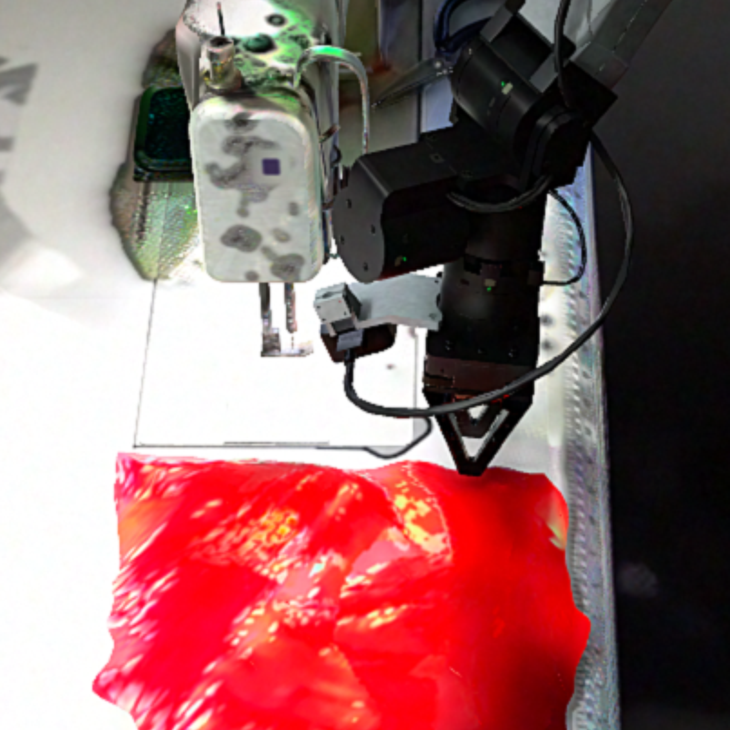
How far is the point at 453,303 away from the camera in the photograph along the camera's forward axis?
1.474 m

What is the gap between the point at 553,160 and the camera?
4.548 feet

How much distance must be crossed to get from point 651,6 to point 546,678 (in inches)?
15.39

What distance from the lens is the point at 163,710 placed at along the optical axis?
143.1 cm

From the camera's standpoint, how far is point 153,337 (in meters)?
1.659

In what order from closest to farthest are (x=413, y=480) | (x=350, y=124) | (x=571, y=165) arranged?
(x=571, y=165) < (x=413, y=480) < (x=350, y=124)

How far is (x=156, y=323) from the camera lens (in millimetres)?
1669

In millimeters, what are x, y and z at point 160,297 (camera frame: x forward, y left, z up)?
(1686, 139, 45)

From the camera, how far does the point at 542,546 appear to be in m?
1.508

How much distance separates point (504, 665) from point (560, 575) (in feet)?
0.295

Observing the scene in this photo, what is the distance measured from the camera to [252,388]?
162.3 cm

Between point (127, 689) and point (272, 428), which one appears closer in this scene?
point (127, 689)

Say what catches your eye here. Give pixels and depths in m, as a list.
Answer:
- red fabric [392,616]: 1.461 m
- white flat plate [281,421]: 1.602 m

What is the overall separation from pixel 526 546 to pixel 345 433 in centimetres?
15.8

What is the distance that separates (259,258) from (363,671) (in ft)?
0.882

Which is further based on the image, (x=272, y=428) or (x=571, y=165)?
(x=272, y=428)

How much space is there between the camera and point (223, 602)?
4.822 ft

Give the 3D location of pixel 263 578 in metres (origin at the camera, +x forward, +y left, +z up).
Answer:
(1.481, 0.060, -0.128)
